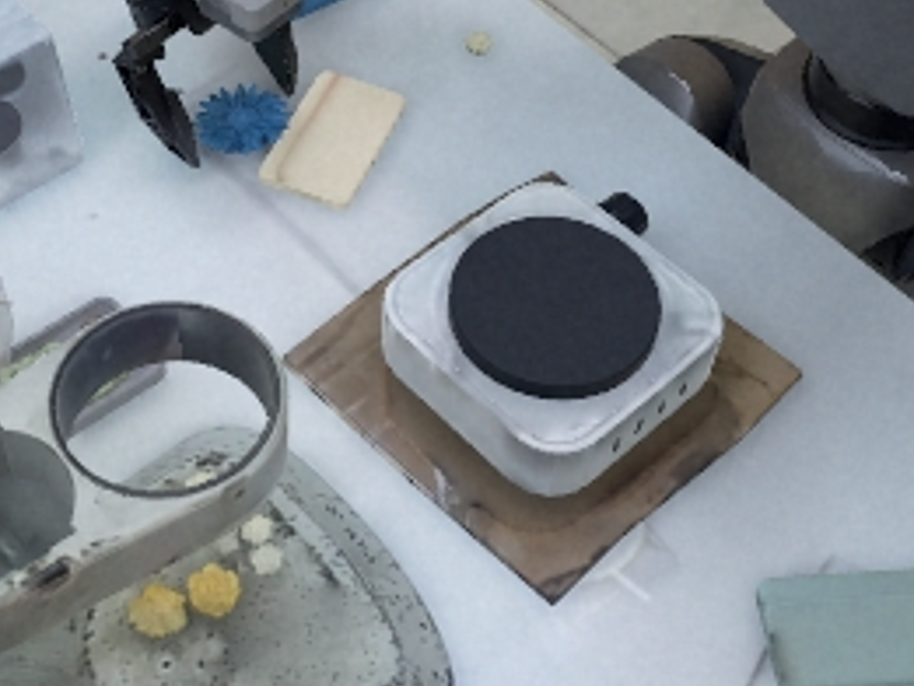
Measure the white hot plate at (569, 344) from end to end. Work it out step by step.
True size: about 13.9 cm
Edges: (466, 226), (641, 437)
Apparent size = sqrt((641 - 466)^2 + (437 - 226)^2) = 274 px
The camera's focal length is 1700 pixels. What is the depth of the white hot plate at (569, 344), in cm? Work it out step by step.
Depth = focal length * true size / apparent size = 1700 * 13.9 / 274 = 86.2 cm
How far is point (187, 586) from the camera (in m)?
0.767
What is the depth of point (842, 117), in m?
0.994
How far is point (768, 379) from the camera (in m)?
0.878
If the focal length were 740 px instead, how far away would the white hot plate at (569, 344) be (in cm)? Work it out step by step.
Depth = focal length * true size / apparent size = 740 * 13.9 / 274 = 37.5 cm
